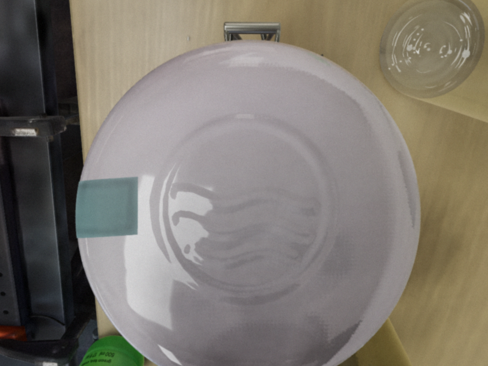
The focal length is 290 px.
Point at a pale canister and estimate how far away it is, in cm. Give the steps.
Location: (292, 205)
Edges: (126, 340), (370, 90)
Apparent size = sqrt((370 - 126)^2 + (340 - 90)^2) = 349 px
Physical size: about 9.0 cm
Depth = focal length * physical size / apparent size = 290 * 9.0 / 349 = 7.5 cm
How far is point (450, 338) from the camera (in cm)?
34.6
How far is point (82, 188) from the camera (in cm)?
7.9
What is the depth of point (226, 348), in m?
0.07
